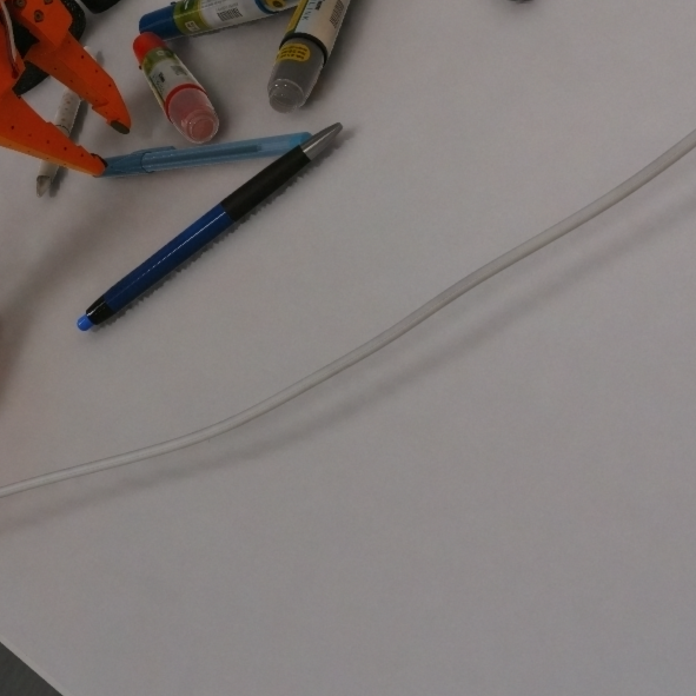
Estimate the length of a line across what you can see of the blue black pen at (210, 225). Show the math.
True size: about 13.7 cm
Edge pixels: (79, 328), (341, 123)
Apparent size = sqrt((341 - 79)^2 + (328 - 123)^2) = 333 px
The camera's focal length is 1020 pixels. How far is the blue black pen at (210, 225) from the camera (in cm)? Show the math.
Depth = focal length * true size / apparent size = 1020 * 13.7 / 333 = 42.0 cm
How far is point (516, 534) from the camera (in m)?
0.248
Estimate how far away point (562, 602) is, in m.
0.230
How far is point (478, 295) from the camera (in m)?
0.307
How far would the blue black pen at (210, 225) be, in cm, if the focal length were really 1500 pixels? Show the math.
Depth = focal length * true size / apparent size = 1500 * 13.7 / 333 = 61.7 cm
